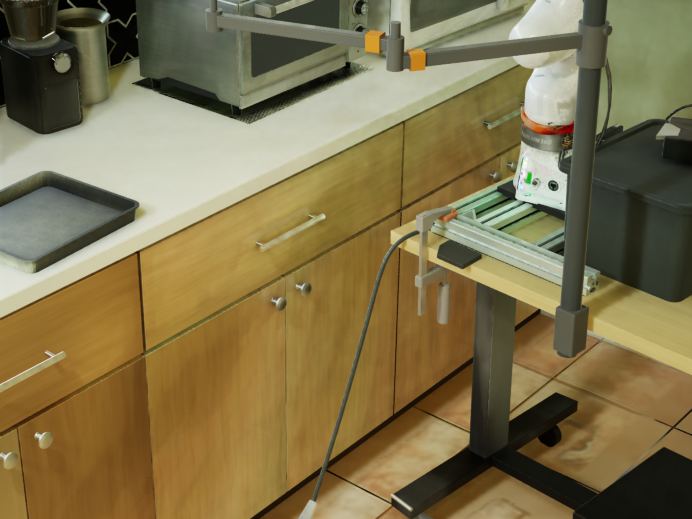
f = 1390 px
From this vantage point, how far off is pixel <13, 208>?
Answer: It's 2.53 m away.
From this vantage point, how far off is the coffee grinder at <46, 88>?
Answer: It's 2.79 m away.
From this vantage point, how far off is the baking tray at <44, 215>?
Answer: It's 2.51 m away.
From this vantage point, how far off is pixel <201, 53>?
Answer: It's 2.91 m away.
From this vantage point, how far off is pixel <237, 224>?
Answer: It's 2.67 m away.
From this vantage point, how far off is pixel <124, 279>?
Answer: It's 2.47 m away.
Where along the depth axis is pixel <447, 450>, counting from the camera?
Answer: About 3.46 m from the camera.
Depth of pixel <274, 443> from the viewer?
Answer: Depth: 3.01 m.
